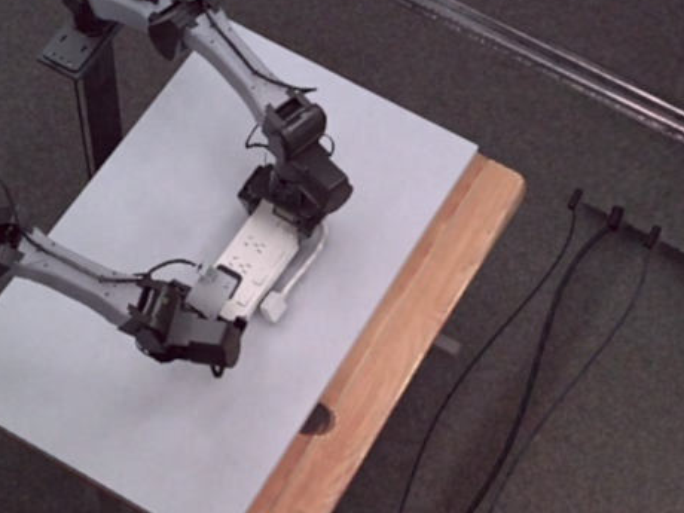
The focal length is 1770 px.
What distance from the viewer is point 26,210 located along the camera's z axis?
237.5 centimetres

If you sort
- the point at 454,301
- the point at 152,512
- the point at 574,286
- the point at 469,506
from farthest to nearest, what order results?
the point at 574,286 > the point at 469,506 > the point at 454,301 > the point at 152,512

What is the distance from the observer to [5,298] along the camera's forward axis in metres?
2.718

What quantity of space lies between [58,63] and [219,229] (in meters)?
0.402

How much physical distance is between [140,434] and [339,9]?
1413 mm

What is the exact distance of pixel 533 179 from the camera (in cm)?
357.7

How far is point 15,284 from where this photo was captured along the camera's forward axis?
2.730 metres

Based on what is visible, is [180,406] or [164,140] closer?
[180,406]

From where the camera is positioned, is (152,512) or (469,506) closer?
(152,512)

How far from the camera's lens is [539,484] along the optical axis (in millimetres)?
3261

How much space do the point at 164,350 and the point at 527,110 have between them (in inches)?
55.84

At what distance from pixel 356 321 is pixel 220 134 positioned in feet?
1.313

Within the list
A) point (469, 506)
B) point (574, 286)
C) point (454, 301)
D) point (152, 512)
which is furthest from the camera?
point (574, 286)

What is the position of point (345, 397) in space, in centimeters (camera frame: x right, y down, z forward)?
(0.6, 21.4, 268.8)

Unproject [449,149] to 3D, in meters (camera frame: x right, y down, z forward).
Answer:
(0.176, -0.174, 2.885)

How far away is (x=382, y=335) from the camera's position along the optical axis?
2742 millimetres

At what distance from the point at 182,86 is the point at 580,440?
1019mm

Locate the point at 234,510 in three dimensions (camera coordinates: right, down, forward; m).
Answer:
(-0.156, 0.368, 2.570)

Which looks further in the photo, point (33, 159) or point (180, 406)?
point (33, 159)

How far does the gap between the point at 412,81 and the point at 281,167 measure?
1.110 metres

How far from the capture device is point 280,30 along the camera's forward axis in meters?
3.723

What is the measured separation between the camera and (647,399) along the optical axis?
3.353 m

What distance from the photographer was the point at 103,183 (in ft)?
9.266
